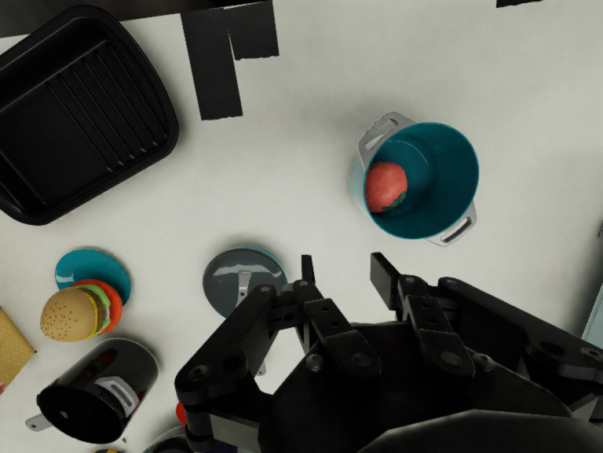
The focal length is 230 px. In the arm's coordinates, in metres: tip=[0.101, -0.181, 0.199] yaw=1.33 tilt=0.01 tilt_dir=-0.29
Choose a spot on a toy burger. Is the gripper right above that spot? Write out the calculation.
Toy burger: pixel (85, 321)
Spot straight below the gripper: (320, 214)
Offset right in the image ≈ -0.297 m
Offset up in the image ≈ -0.110 m
Image right, in the arm's axes = (cos(yaw), sin(yaw)) = (cos(1.33), sin(1.33)) = (0.238, 0.971)
Image up, in the arm's axes = (-sin(yaw), cos(yaw)) = (-0.971, 0.238)
Move = offset right × image right + offset up × image up = -0.297 × (0.238, 0.971) + (-0.110) × (-0.971, 0.238) = (0.036, -0.315) m
Target = tip + move = (0.101, -0.181) + (0.036, -0.315) = (0.137, -0.496) m
Length of the move = √(0.036² + (-0.315)²) = 0.317 m
Lined up (within 0.02 m)? 0.317 ≥ 0.02, so no
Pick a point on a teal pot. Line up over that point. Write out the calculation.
Teal pot: pixel (451, 167)
Spot straight below the gripper: (320, 214)
Offset right in the image ≈ 0.143 m
Offset up in the image ≈ 0.059 m
Image right, in the arm's axes = (cos(yaw), sin(yaw)) = (cos(1.33), sin(1.33)) = (0.238, 0.971)
Image up, in the arm's axes = (-sin(yaw), cos(yaw)) = (-0.971, 0.238)
Move = offset right × image right + offset up × image up = 0.143 × (0.238, 0.971) + 0.059 × (-0.971, 0.238) = (-0.023, 0.153) m
Target = tip + move = (0.101, -0.181) + (-0.023, 0.153) = (0.078, -0.028) m
Length of the move = √((-0.023)² + 0.153²) = 0.155 m
Lined up already (within 0.02 m)? 0.155 ≥ 0.02, so no
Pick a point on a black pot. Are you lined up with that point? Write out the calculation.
Black pot: pixel (103, 378)
Spot straight below the gripper: (320, 214)
Offset right in the image ≈ -0.283 m
Offset up in the image ≈ -0.183 m
Image right, in the arm's axes = (cos(yaw), sin(yaw)) = (cos(1.33), sin(1.33)) = (0.238, 0.971)
Image up, in the arm's axes = (-sin(yaw), cos(yaw)) = (-0.971, 0.238)
Move = offset right × image right + offset up × image up = -0.283 × (0.238, 0.971) + (-0.183) × (-0.971, 0.238) = (0.110, -0.318) m
Target = tip + move = (0.101, -0.181) + (0.110, -0.318) = (0.211, -0.499) m
Length of the move = √(0.110² + (-0.318)²) = 0.336 m
Lined up (within 0.02 m)? 0.336 ≥ 0.02, so no
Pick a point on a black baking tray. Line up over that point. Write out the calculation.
Black baking tray: pixel (77, 91)
Spot straight below the gripper: (320, 214)
Offset right in the image ≈ -0.278 m
Offset up in the image ≈ 0.156 m
Image right, in the arm's axes = (cos(yaw), sin(yaw)) = (cos(1.33), sin(1.33)) = (0.238, 0.971)
Image up, in the arm's axes = (-sin(yaw), cos(yaw)) = (-0.971, 0.238)
Move = offset right × image right + offset up × image up = -0.278 × (0.238, 0.971) + 0.156 × (-0.971, 0.238) = (-0.218, -0.233) m
Target = tip + move = (0.101, -0.181) + (-0.218, -0.233) = (-0.117, -0.414) m
Length of the move = √((-0.218)² + (-0.233)²) = 0.319 m
Lined up already (within 0.02 m)? 0.319 ≥ 0.02, so no
